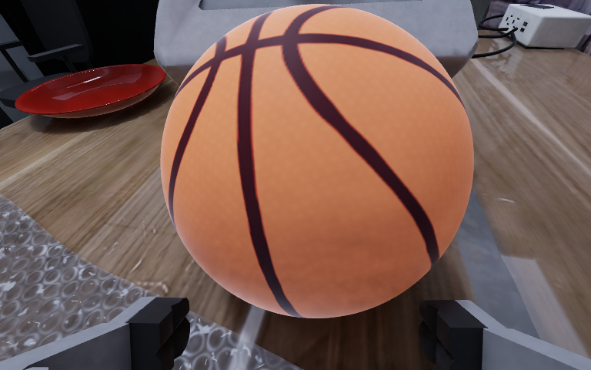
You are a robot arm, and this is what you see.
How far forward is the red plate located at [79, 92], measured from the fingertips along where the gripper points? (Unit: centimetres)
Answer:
25.3cm
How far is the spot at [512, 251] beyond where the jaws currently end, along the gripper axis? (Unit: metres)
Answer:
0.057m
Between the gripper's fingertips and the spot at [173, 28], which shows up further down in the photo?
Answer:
The gripper's fingertips
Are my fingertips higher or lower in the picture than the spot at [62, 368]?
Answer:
Higher
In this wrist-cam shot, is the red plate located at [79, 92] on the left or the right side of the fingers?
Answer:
Left
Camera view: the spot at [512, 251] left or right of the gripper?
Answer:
Right
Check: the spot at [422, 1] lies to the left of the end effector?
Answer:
No
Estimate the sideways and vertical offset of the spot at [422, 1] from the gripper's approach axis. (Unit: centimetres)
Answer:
Right 7.3cm; up 15.3cm
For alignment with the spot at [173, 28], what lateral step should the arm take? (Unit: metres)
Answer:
Left 0.082m
